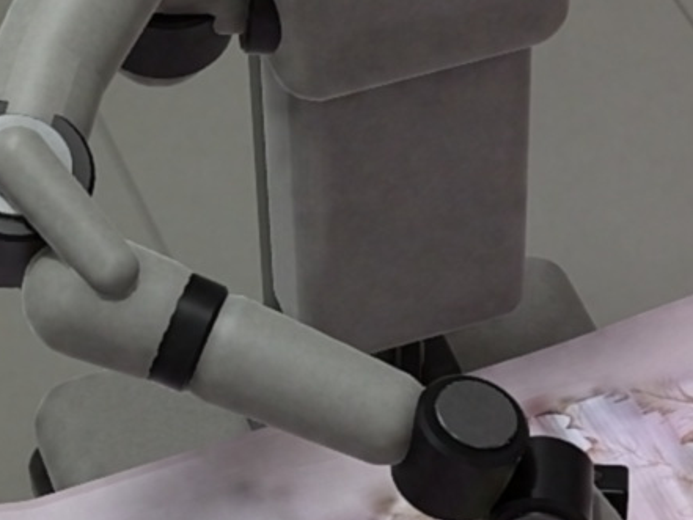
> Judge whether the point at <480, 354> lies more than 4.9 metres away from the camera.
No
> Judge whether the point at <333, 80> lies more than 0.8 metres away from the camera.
Yes
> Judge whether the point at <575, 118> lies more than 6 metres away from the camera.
No
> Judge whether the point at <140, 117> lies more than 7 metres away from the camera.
No
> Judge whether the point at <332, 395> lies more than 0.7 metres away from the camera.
Yes
